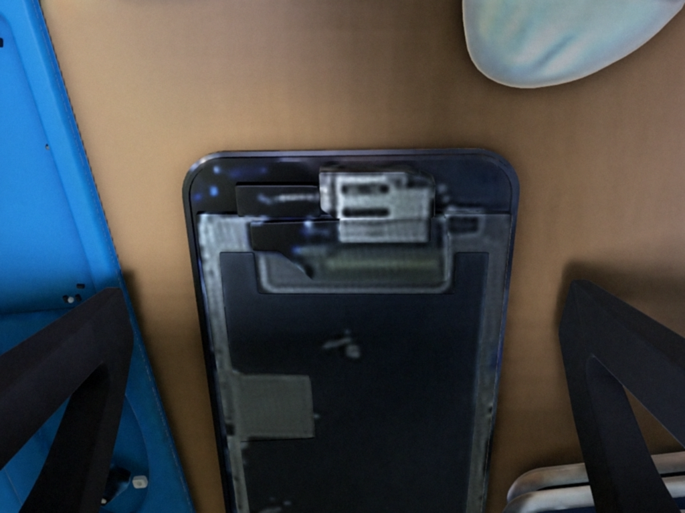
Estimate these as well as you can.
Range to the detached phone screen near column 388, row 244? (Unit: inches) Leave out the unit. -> 5.1
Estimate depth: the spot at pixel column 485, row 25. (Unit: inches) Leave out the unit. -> 4.2
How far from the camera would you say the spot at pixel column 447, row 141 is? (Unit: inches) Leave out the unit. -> 4.9
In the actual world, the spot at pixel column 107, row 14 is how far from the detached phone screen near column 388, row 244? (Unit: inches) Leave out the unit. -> 2.6
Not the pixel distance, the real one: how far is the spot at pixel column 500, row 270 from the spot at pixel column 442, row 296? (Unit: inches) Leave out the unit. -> 0.5
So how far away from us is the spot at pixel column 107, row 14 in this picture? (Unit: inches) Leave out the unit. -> 4.6
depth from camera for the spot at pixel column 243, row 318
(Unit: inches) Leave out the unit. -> 5.5
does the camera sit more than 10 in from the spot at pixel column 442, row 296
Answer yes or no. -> No.
